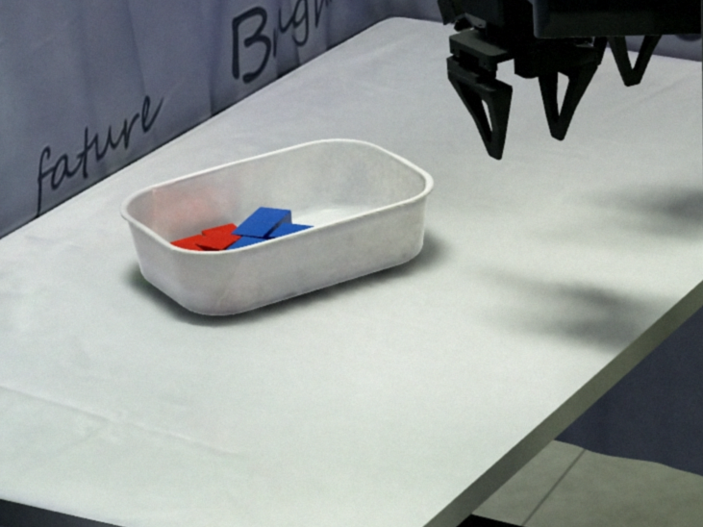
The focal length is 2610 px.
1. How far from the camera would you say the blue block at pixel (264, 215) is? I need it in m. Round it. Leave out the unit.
2.3
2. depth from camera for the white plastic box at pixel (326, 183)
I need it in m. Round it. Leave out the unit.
2.4
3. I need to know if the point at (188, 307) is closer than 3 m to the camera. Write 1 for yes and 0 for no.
1
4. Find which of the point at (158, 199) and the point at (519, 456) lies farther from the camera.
point at (158, 199)
